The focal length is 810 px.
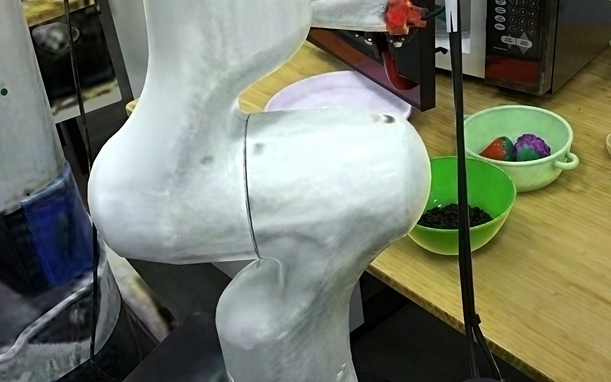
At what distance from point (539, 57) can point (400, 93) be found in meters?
0.214

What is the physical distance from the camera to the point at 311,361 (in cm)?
64.6

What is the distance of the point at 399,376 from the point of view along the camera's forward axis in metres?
1.927

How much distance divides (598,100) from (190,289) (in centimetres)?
135.4

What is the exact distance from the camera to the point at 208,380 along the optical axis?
992 millimetres

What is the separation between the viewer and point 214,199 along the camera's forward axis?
1.826 ft

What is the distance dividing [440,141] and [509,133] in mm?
102

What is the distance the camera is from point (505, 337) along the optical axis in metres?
0.887

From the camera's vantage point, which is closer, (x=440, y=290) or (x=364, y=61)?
(x=440, y=290)

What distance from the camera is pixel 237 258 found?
1.950ft

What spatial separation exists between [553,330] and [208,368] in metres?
0.418

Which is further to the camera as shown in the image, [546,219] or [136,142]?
[546,219]

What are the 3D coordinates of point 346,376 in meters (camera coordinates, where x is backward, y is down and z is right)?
(-0.693, 0.159, 0.035)

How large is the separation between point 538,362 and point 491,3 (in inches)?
23.40

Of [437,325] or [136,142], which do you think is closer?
[136,142]

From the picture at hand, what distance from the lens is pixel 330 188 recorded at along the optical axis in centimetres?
55.1

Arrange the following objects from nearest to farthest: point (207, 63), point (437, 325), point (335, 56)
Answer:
point (207, 63), point (335, 56), point (437, 325)

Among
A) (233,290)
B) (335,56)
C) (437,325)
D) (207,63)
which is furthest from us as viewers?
(437,325)

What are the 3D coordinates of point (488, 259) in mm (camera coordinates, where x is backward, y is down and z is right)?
(-996, 84, 225)

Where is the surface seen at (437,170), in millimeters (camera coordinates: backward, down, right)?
(-1068, -27, 175)

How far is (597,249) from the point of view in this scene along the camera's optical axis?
3.228 feet

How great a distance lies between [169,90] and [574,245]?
0.644m

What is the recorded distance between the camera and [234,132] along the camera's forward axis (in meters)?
0.570
